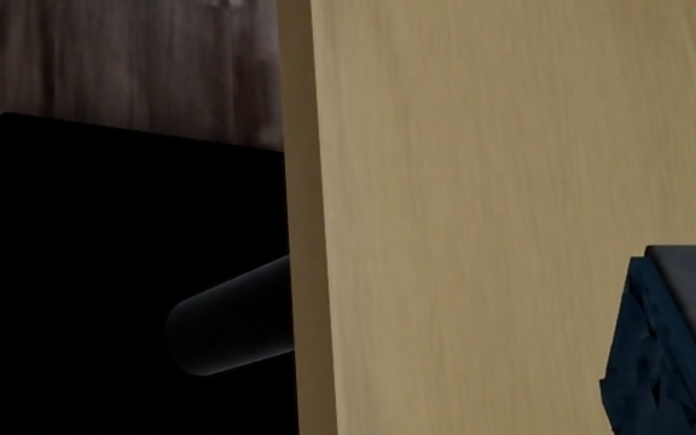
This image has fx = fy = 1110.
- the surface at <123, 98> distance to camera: 109.9 cm
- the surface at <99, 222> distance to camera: 103.8 cm
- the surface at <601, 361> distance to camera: 34.4 cm
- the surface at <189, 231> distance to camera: 108.9 cm
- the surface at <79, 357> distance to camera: 99.5 cm
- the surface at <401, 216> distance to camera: 31.6 cm
